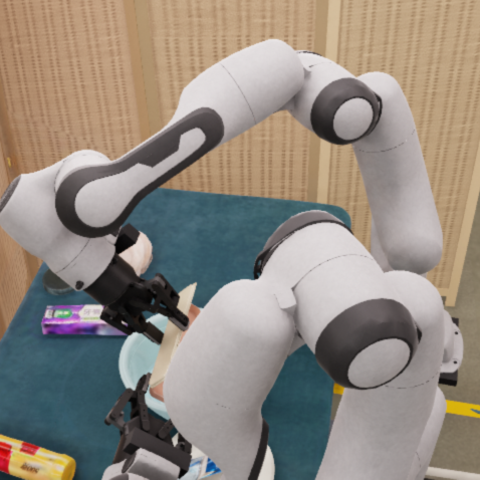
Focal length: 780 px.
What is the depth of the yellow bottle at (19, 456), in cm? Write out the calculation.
Actual size: about 5.9 cm
Edge pixels: (13, 475), (24, 442)
Size in the image = sqrt((24 - 13)^2 + (475 - 442)^2) = 35 px
Depth = focal length * actual size / size in the image = 780 * 5.9 / 35 = 131.5 cm
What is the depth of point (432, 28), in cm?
211.9
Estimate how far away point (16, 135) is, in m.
2.472
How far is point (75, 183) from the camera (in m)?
1.032
